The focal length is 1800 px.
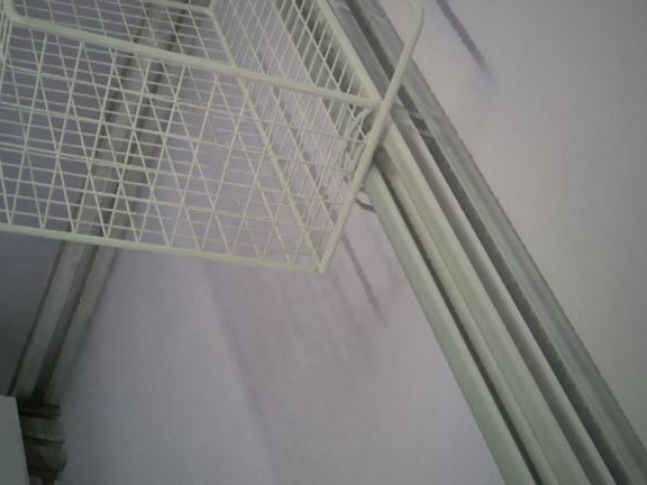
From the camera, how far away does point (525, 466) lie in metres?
0.54

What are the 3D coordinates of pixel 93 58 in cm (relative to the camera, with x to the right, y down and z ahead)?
(-14.0, -11.2, 109.5)

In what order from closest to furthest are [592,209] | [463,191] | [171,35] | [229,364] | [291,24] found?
[592,209] < [463,191] < [291,24] < [229,364] < [171,35]

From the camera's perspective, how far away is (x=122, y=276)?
1.11m

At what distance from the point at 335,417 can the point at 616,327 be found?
0.22m

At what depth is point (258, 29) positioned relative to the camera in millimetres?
965

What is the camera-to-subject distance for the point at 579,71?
624 millimetres

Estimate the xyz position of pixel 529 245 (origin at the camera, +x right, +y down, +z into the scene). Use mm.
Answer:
(72, 1, 632)

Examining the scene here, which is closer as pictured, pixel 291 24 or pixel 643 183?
pixel 643 183

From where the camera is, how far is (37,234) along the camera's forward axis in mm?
678

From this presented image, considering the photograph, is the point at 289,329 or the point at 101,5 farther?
the point at 101,5

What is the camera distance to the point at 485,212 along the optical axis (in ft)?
2.11

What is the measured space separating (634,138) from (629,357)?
0.240 ft

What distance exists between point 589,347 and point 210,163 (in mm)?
450

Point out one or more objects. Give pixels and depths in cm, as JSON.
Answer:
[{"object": "white wire basket", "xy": [343, 218], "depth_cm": 69.9}]

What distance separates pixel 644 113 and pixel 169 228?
0.51 meters

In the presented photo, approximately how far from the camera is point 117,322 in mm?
1103

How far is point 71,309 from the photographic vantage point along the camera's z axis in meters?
1.16
